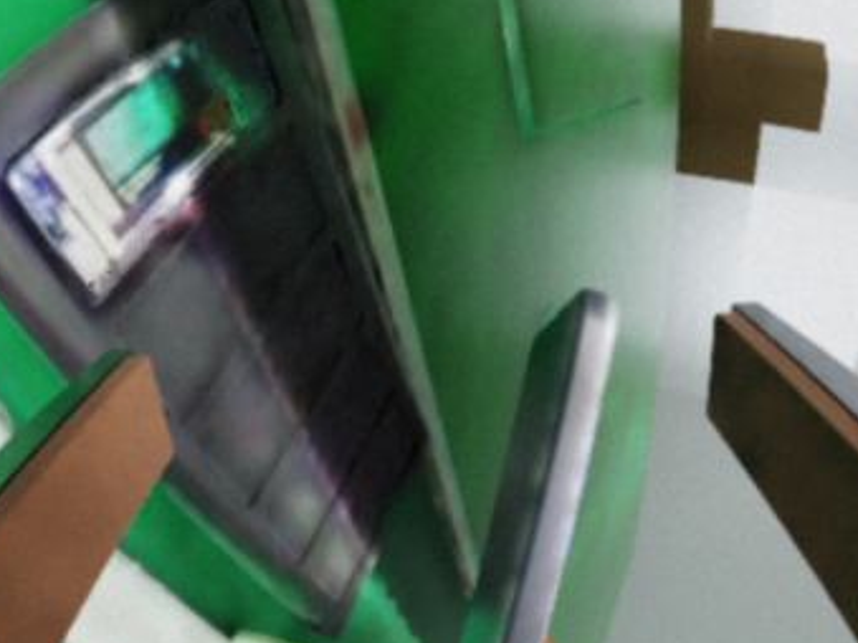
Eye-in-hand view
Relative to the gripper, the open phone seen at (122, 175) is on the left.
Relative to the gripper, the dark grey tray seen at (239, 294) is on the left.
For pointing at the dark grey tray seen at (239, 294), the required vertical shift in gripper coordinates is down.
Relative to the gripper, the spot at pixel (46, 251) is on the left.
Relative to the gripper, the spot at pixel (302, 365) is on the left.
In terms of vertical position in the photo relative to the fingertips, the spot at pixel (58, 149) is further up.
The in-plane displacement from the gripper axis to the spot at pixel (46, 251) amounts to 16.7 centimetres left and 2.2 centimetres down.
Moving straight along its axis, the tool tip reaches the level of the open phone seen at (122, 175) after 21.9 centimetres.
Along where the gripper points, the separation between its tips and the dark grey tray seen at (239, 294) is 29.9 centimetres.
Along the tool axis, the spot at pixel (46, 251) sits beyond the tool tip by 17.8 centimetres.
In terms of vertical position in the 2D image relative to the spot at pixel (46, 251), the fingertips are further down.
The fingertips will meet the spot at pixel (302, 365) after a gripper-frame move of 9.4 centimetres left, 15.3 centimetres down and 35.3 centimetres forward.
